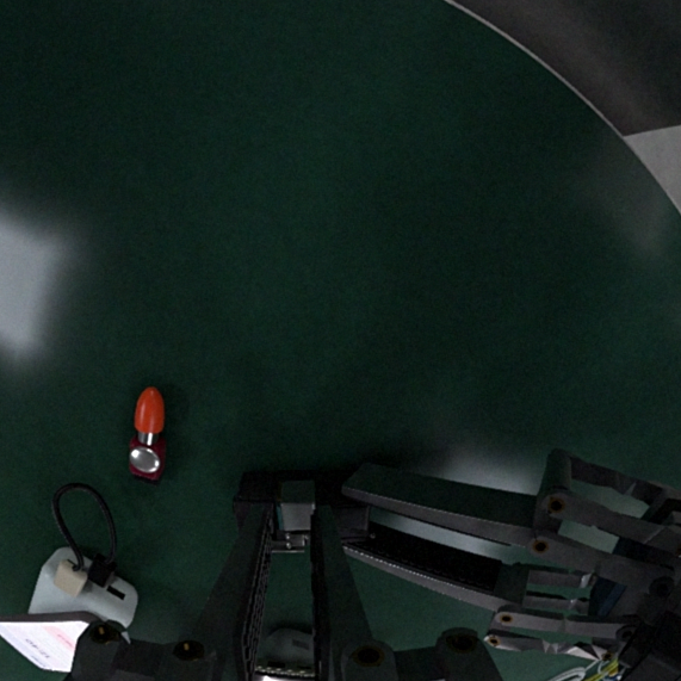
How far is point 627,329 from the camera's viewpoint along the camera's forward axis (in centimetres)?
17.2

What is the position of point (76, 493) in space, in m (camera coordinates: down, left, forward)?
(0.087, 0.152, 0.167)

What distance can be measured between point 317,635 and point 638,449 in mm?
249

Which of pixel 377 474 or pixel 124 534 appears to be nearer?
pixel 377 474

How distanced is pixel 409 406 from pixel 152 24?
21.6 cm

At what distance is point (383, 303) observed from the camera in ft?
0.515

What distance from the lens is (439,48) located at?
130mm

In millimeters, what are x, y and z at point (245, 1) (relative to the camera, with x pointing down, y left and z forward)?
(-152, 36, 117)

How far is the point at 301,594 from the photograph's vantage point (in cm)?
19.8

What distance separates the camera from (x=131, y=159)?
0.429 ft

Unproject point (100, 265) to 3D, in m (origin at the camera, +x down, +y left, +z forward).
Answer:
(-0.035, 0.104, 0.140)

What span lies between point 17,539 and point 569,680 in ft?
2.211

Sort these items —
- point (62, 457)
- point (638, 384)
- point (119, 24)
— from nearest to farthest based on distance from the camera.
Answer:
point (119, 24)
point (62, 457)
point (638, 384)

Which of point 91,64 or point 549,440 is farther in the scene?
point 549,440

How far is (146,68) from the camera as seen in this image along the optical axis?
0.120 meters

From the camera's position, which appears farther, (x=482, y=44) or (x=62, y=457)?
(x=62, y=457)

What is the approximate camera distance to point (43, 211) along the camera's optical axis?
13.0 centimetres

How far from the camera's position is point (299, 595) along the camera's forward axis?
198 mm

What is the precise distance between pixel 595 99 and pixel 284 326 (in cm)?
22.0

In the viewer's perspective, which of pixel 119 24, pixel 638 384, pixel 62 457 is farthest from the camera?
pixel 638 384

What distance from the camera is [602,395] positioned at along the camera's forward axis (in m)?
0.181

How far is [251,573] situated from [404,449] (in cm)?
10.6

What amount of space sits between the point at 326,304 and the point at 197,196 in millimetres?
70
